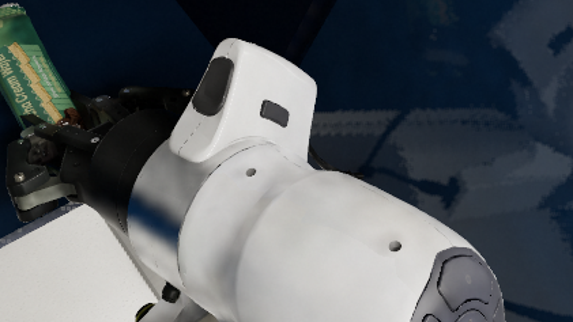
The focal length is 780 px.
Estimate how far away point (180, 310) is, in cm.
42.9
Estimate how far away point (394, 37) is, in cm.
48.6
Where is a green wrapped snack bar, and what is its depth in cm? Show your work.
Pixel: (30, 78)
Endpoints: (0, 89), (51, 61)
Size in the image = sqrt((51 - 0)**2 + (89 - 61)**2) = 58 px
Actual size ~ 4.0 cm
Distance from the camera = focal length * actual size / size in the image = 780 * 4.0 / 58 = 53.8 cm
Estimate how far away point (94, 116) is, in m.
0.533
